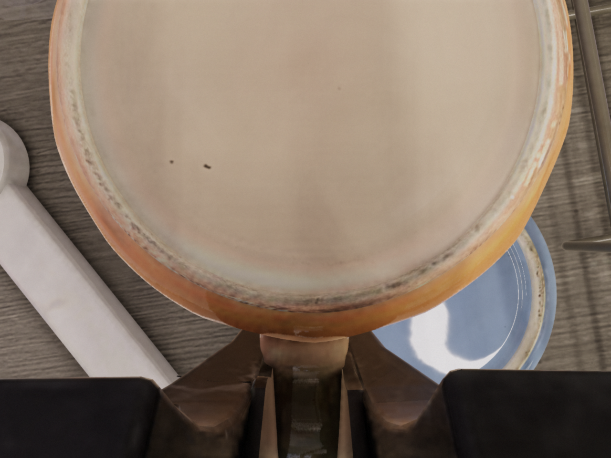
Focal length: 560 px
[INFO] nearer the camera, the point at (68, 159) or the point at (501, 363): the point at (68, 159)
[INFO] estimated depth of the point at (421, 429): 0.043m
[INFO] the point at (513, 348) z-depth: 0.214m
